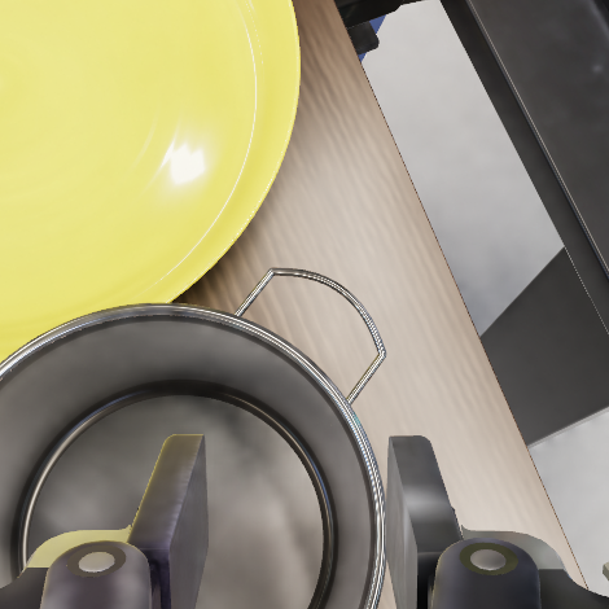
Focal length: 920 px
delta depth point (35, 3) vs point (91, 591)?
18.5 centimeters

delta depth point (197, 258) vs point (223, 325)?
6.7 centimeters

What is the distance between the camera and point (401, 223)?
28.0 centimeters

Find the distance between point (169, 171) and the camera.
27.5 centimeters

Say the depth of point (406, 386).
26.6 centimeters

